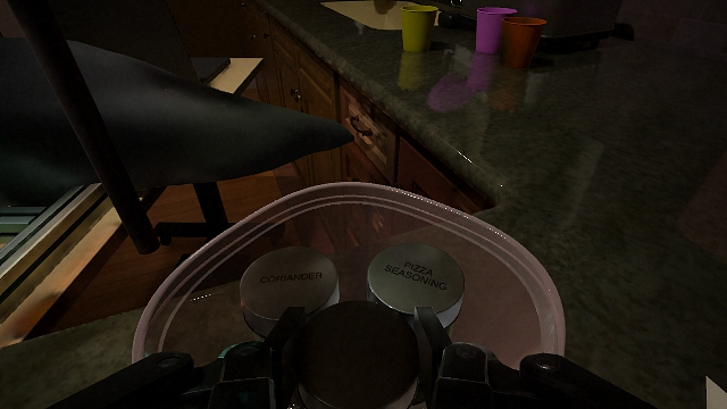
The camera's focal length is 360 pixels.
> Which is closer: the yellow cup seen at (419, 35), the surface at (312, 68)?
The yellow cup seen at (419, 35).
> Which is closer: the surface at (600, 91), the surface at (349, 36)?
The surface at (600, 91).
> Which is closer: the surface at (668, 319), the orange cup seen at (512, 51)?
The surface at (668, 319).
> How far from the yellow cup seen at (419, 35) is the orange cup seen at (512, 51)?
21.0 centimetres.
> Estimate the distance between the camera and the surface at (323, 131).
68.3 centimetres.
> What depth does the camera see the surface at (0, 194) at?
54.1 centimetres.
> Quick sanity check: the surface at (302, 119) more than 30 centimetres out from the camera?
Yes.
